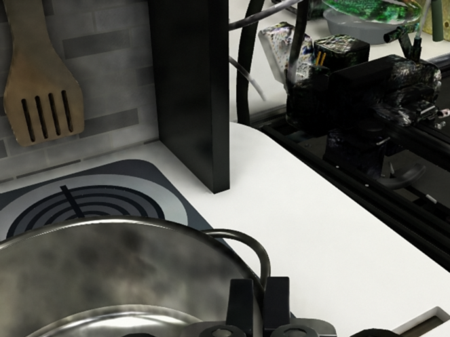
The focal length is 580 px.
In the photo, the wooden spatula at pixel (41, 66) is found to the left of the gripper.
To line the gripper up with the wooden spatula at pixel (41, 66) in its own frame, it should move 130 millimeters to the left and 75 millimeters up.
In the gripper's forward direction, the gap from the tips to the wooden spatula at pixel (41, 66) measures 179 millimeters.
